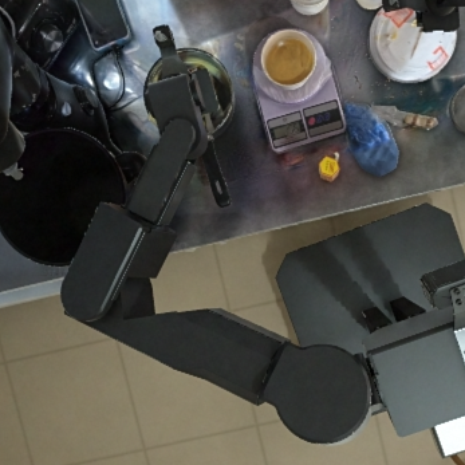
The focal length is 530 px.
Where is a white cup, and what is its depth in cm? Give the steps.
Position in the image: (282, 62)
Endpoints: (288, 29), (288, 89)
Apparent size = 89 - 29 = 60 px
Actual size ≈ 11.0 cm
Depth = focal length × actual size / apparent size = 530 × 11.0 / 60 = 97.2 cm
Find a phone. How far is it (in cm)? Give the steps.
Position in the image: (99, 27)
Endpoints: (80, 15), (119, 2)
Apparent size = √((119 - 80)² + (15 - 2)²) = 41 px
Actual size ≈ 8.3 cm
Depth = focal length × actual size / apparent size = 530 × 8.3 / 41 = 107.3 cm
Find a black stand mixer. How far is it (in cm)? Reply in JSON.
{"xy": [0, 98], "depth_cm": 70.1}
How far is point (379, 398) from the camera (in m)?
0.67
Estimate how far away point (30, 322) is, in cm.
204.6
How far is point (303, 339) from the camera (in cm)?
176.4
